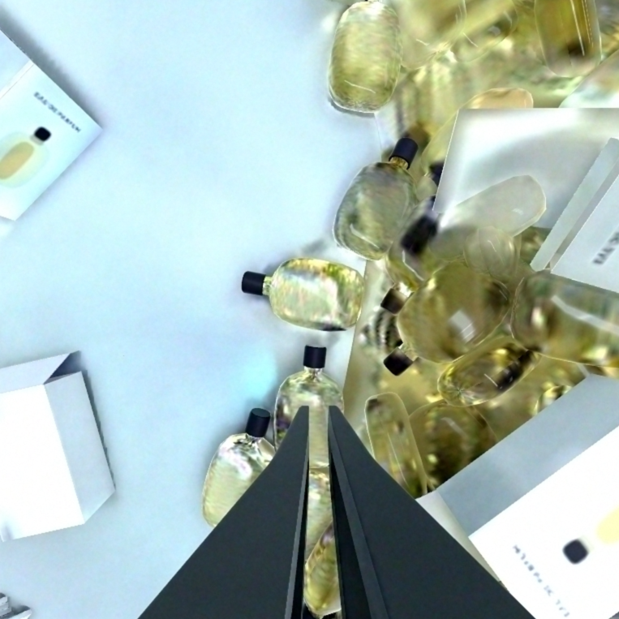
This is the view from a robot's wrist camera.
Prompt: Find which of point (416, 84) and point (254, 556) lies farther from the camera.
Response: Point (416, 84)

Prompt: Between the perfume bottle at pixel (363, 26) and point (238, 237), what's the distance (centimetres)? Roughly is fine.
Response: 15 cm

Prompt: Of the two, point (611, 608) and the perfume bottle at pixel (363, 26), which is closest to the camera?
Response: Point (611, 608)

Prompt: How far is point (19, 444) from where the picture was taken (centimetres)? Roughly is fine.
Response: 17 cm

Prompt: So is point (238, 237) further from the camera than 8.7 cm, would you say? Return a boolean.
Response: True

